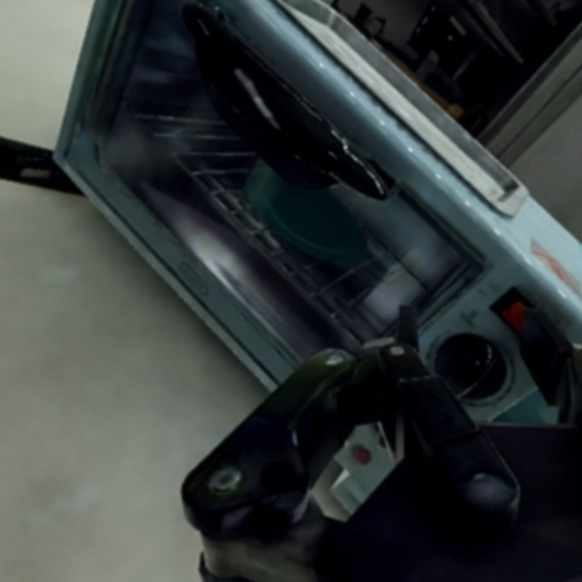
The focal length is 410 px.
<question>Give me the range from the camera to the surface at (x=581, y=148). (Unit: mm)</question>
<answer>967 millimeters.</answer>
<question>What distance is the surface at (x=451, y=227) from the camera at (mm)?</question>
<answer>173 millimeters.</answer>
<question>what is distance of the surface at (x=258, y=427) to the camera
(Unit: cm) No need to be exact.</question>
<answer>10 centimeters.</answer>
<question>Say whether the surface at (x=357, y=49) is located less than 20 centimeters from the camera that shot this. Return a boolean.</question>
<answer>False</answer>
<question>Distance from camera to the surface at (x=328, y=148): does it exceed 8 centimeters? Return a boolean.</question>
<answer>True</answer>
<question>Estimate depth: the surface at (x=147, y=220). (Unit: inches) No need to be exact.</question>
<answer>11 inches.</answer>
